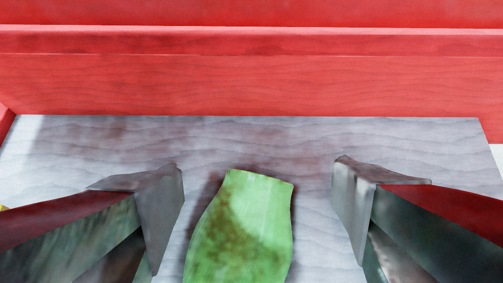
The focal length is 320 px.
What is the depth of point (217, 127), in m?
0.129
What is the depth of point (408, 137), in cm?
12.8
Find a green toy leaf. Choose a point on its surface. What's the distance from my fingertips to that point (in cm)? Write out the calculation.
Where the fingertips would meet: pixel (256, 173), depth ≈ 10.0 cm
Green toy leaf: pixel (248, 245), depth ≈ 9.6 cm
Forward = object depth - fingertip depth = 9.6 - 10.0 = -0.4 cm
Right of the fingertips ≈ -0.2 cm
Down from the fingertips ≈ 2.1 cm
Distance = √(forward² + right² + down²) = √((-0.4)² + (-0.2)² + 2.1²) = 2.1 cm
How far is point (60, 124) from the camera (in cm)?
12.9
